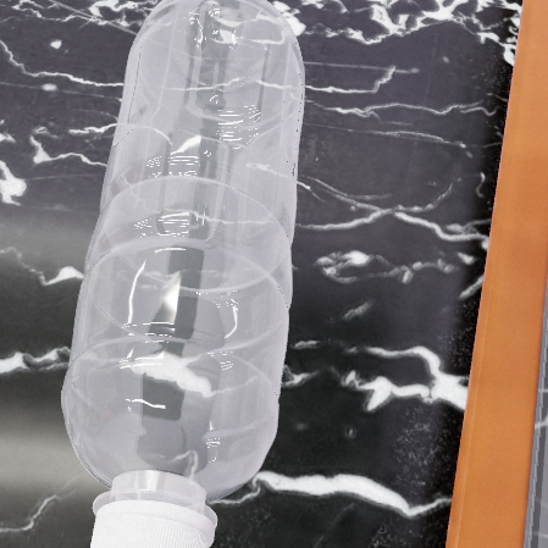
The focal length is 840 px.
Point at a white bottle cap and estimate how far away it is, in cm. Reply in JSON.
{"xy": [127, 544], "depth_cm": 20.4}
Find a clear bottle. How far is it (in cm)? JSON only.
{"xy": [205, 369], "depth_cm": 21.4}
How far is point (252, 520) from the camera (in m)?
0.254
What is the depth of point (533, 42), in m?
0.356
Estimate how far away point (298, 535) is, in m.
0.253
